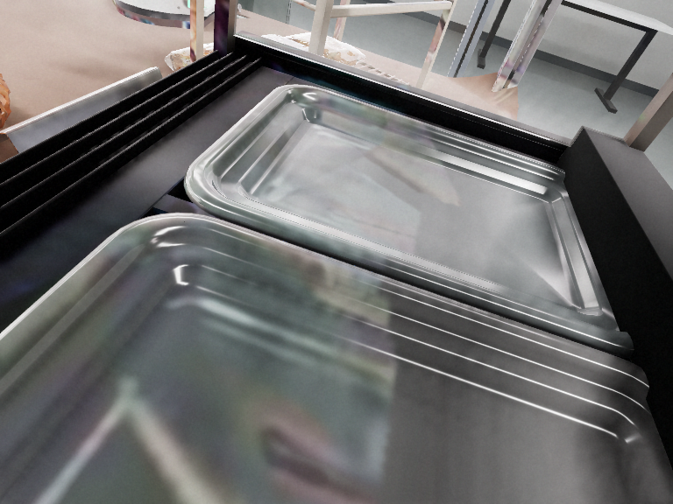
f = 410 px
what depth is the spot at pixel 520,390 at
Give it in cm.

~17.5 cm

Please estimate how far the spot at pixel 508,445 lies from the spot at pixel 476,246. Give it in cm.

~12.4 cm

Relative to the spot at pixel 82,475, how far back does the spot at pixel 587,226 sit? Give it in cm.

~14.9 cm

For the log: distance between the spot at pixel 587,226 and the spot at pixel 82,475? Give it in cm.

~29.4 cm

